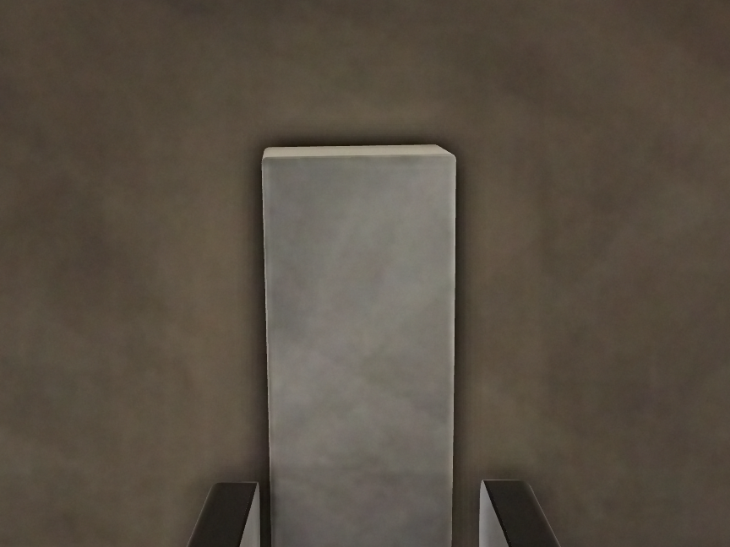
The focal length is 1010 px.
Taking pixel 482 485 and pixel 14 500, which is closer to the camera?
pixel 482 485

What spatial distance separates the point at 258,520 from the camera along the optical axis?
141 mm

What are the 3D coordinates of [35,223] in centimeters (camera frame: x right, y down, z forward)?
(-4.9, -0.8, 14.9)

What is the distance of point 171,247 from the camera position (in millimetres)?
151

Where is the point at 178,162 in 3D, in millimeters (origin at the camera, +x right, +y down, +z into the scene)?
(-27, -16, 148)

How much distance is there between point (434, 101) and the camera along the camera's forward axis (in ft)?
0.480

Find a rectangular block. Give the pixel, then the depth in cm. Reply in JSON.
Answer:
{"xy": [339, 373], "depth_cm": 13.8}

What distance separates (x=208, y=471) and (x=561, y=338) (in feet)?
0.195

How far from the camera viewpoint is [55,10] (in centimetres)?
14.1

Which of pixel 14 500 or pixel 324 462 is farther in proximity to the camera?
pixel 14 500

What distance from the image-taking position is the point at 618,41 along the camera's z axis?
14.5 centimetres

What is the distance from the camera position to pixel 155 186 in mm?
148

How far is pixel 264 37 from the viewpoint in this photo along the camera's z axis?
143mm

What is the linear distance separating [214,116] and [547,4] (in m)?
0.051

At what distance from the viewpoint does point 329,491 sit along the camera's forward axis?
14.1 centimetres

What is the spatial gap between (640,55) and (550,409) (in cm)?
5.5

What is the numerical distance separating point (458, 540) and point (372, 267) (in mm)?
53
